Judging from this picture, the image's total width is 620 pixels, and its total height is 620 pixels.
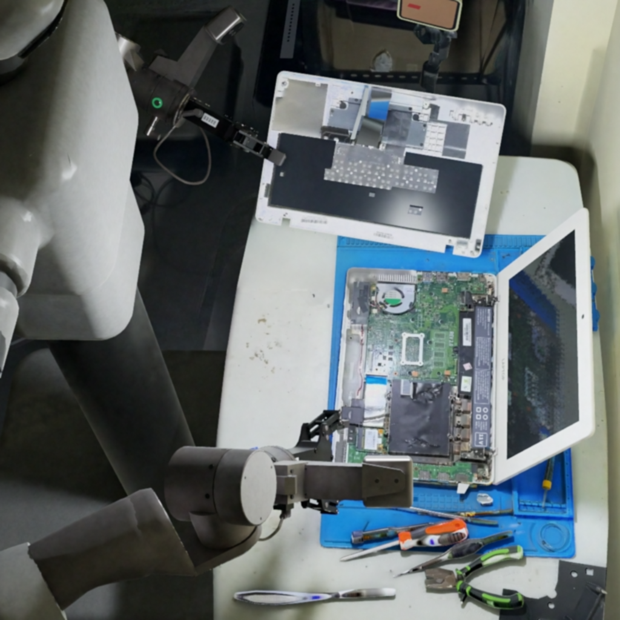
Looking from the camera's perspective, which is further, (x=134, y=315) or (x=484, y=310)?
(x=484, y=310)

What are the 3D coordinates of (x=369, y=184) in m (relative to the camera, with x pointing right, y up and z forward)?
(0.078, 0.164, 1.525)

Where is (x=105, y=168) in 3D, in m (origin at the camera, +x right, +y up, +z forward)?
(-0.196, 0.136, 1.116)

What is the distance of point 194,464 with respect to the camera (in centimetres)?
102.2

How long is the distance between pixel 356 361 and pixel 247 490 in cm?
52.6

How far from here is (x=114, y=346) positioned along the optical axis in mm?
1405

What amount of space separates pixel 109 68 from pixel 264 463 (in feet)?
1.351

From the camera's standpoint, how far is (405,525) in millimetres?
1399

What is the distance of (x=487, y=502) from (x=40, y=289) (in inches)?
23.62

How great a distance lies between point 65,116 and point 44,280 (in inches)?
7.00

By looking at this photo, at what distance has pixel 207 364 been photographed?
6.540ft

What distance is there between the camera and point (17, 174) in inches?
39.34

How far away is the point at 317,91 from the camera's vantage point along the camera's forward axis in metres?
1.522

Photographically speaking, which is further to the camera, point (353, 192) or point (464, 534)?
point (353, 192)

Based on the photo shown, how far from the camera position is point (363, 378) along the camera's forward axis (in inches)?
58.92

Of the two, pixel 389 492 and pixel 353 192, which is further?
pixel 353 192

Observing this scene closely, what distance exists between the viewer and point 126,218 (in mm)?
1285
